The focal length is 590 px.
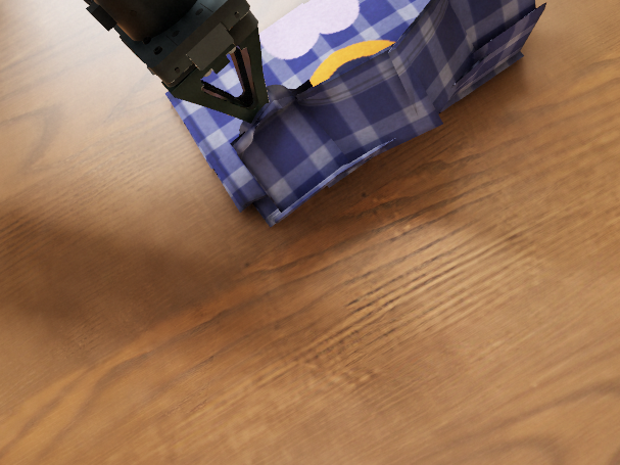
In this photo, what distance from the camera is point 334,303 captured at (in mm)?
500

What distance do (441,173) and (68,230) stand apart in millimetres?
329

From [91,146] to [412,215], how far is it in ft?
0.954

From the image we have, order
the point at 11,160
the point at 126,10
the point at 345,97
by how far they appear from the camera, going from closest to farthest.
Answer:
the point at 126,10 → the point at 345,97 → the point at 11,160

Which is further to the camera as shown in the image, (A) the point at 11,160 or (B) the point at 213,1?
(A) the point at 11,160

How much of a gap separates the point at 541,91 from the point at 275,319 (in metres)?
0.304

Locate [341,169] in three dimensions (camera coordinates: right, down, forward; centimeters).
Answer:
(2.3, -4.8, 43.6)

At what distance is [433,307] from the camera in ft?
1.633

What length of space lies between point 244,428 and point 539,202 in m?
0.308

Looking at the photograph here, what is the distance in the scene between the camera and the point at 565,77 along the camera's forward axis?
51.7 centimetres

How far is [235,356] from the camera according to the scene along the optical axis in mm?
497

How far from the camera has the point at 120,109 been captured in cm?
52.4

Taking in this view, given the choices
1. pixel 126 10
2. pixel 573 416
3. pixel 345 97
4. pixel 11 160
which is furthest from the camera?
pixel 11 160

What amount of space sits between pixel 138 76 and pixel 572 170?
1.286 ft

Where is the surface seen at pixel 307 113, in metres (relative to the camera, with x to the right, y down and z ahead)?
(-0.002, -0.087, 0.427)

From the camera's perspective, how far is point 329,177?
17.22 inches

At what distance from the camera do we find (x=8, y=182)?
1.702ft

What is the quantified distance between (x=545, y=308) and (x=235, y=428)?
0.271 metres

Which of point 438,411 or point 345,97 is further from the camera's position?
point 438,411

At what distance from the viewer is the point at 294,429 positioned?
490 millimetres

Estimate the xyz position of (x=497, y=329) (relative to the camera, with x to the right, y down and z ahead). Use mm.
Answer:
(153, 78, 494)

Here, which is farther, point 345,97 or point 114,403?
point 114,403

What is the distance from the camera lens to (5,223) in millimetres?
515
